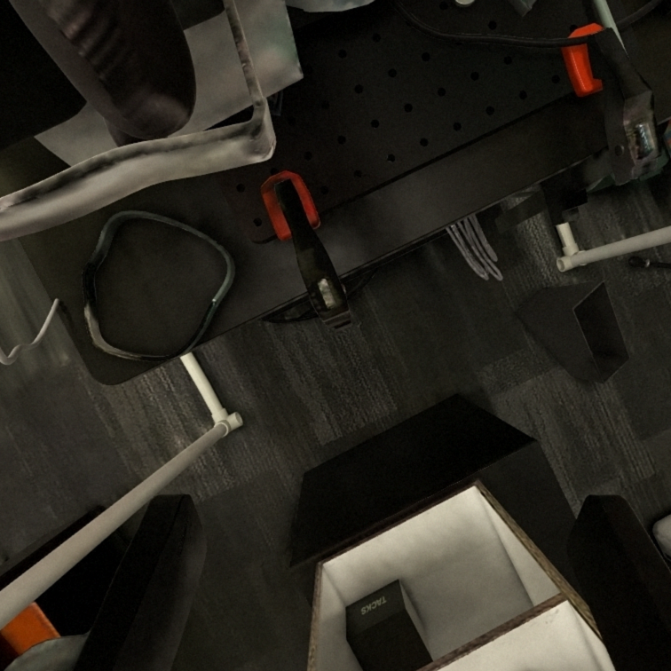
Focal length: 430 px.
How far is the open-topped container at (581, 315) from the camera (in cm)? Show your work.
True span ≈ 26.7 cm
Edge pixels: (551, 287), (622, 367)
Span in the image = √((622 − 551)² + (367 − 287)²) = 107 px
Depth = focal length × true span / span in the image = 430 × 26.7 / 107 = 107.3 cm
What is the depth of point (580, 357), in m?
1.081
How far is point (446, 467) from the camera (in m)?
0.816
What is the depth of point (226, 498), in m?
1.211
